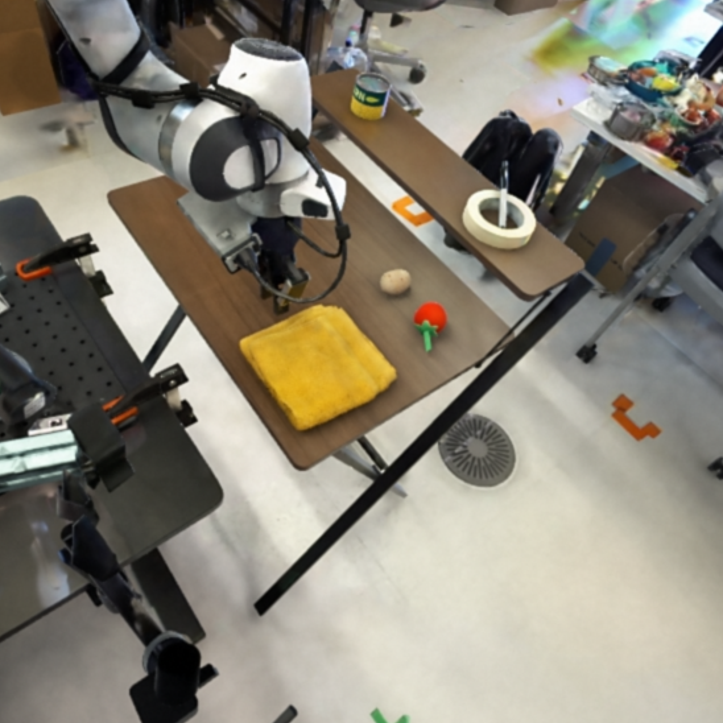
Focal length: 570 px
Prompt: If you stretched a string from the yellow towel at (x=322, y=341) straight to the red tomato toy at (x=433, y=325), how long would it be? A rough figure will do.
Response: 18 cm

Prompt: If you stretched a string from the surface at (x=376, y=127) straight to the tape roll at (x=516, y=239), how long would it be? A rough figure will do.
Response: 35 cm

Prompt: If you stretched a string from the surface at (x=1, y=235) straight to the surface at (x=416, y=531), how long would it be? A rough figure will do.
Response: 114 cm

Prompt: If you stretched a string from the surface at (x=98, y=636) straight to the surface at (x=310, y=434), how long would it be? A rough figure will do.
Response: 82 cm

